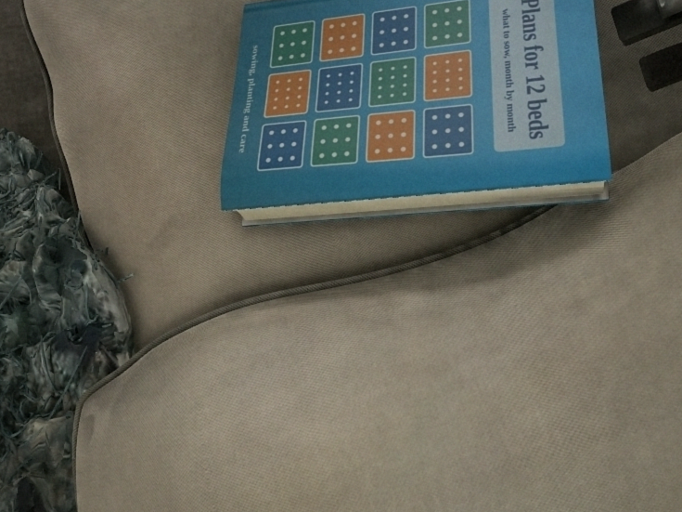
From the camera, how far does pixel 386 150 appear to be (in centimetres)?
44.5

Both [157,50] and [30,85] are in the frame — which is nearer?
[157,50]

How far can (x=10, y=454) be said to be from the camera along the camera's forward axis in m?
0.61

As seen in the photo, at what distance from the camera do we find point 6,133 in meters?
0.64

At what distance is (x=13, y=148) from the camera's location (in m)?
0.64

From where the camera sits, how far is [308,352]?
454 mm

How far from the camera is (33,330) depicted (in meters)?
0.63

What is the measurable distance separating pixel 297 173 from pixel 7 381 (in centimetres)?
32.3

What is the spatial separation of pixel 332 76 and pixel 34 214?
0.930 ft

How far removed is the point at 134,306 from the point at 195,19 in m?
0.22

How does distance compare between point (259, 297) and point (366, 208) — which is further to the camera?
point (259, 297)

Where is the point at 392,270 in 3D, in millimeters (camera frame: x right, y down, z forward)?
(36, 10, 505)

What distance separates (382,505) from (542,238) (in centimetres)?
19.1

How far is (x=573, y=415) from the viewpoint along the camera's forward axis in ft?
1.28

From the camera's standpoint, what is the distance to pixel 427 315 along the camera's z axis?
17.68 inches

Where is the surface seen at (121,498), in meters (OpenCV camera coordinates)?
(-0.151, 0.166, 0.517)

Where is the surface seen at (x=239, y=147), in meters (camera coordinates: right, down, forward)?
(-0.064, -0.069, 0.475)

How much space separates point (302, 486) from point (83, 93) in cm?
33.8

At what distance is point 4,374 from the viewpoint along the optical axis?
2.008 feet

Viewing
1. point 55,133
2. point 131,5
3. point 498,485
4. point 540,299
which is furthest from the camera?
point 55,133

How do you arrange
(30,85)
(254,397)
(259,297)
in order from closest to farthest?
(254,397) → (259,297) → (30,85)

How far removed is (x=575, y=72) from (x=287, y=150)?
0.592 ft

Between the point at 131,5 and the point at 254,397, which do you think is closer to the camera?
the point at 254,397
